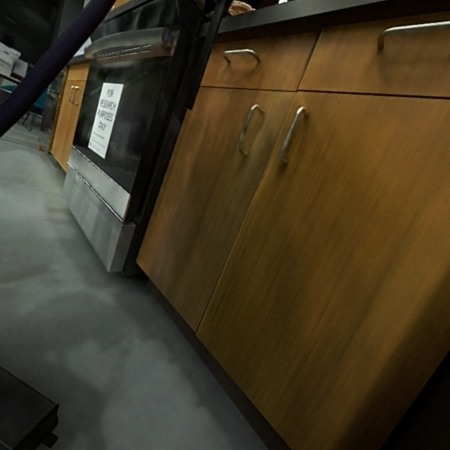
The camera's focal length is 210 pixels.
Measured along its longest side, the cabinet at pixel 192,260 is about 59.3 cm.
From the lens, the cabinet at pixel 192,260 is about 55.0 cm away.
